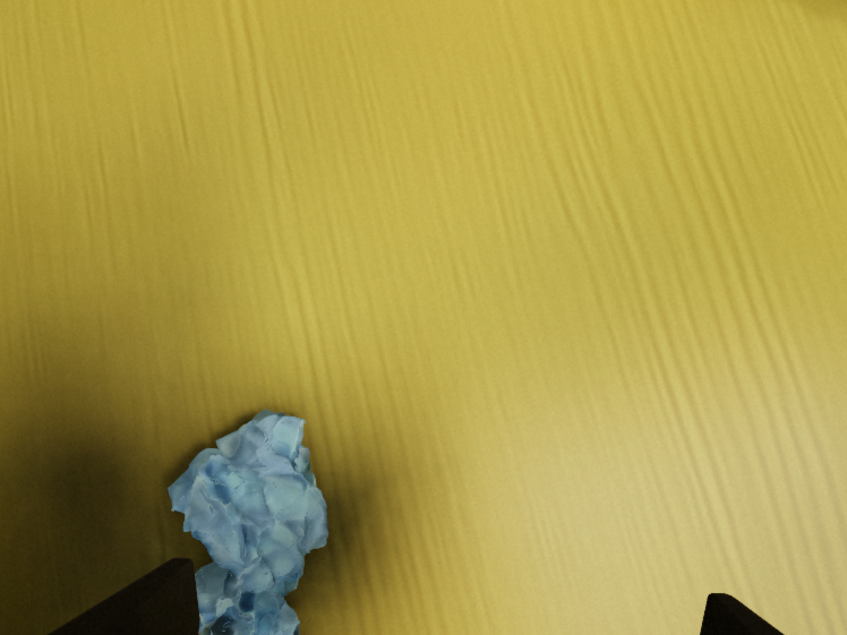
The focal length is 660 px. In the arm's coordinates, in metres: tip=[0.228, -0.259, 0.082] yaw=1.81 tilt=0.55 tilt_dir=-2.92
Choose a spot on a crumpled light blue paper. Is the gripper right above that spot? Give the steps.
Crumpled light blue paper: at (248, 509)
Where the gripper would land: (442, 517)
Offset right in the image ≈ -0.054 m
Offset up in the image ≈ 0.002 m
Image right, in the arm's axes = (cos(yaw), sin(yaw)) = (cos(1.81), sin(1.81)) = (-0.237, 0.972)
Image up, in the arm's axes = (-sin(yaw), cos(yaw)) = (-0.972, -0.237)
Move = offset right × image right + offset up × image up = -0.054 × (-0.237, 0.972) + 0.002 × (-0.972, -0.237) = (0.011, -0.053) m
Target = tip + move = (0.228, -0.259) + (0.011, -0.053) = (0.239, -0.312) m
Distance to move = √(0.011² + (-0.053)²) = 0.054 m
Lined up (within 0.02 m)? 0.054 ≥ 0.02, so no
